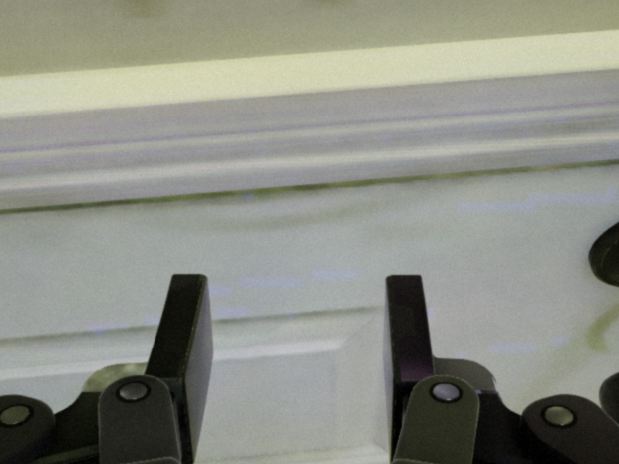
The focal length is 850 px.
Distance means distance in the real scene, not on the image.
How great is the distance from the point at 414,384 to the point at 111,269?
0.241 meters

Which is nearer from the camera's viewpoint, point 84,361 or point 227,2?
point 227,2

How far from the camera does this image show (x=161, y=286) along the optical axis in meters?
0.383

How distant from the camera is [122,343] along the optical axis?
17.22 inches

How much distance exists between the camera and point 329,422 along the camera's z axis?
0.543 meters

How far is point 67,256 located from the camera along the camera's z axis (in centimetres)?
35.6

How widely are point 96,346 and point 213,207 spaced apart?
0.142 m

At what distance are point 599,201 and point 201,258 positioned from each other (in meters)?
0.170

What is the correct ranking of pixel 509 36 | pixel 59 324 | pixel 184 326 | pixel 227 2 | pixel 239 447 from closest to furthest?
pixel 184 326, pixel 227 2, pixel 509 36, pixel 59 324, pixel 239 447

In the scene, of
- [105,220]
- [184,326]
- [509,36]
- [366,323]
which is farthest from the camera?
[366,323]

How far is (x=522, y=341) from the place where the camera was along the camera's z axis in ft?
1.517

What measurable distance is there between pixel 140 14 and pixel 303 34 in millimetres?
49

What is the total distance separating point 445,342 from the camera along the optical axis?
0.455 meters

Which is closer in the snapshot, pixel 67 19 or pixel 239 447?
pixel 67 19

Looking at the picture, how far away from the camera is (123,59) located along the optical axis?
0.857ft

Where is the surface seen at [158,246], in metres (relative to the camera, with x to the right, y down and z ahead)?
(-0.063, 0.006, 0.356)

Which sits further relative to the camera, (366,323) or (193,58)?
(366,323)

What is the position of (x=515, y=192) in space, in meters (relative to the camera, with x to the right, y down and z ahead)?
(0.084, -0.016, 0.343)

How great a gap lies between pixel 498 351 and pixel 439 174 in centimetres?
17.6

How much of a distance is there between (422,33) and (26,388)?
31.0 cm

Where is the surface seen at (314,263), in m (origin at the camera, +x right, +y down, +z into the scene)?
(0.002, 0.014, 0.377)

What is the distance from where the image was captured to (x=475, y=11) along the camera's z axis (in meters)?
0.256

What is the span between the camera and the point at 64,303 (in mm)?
389
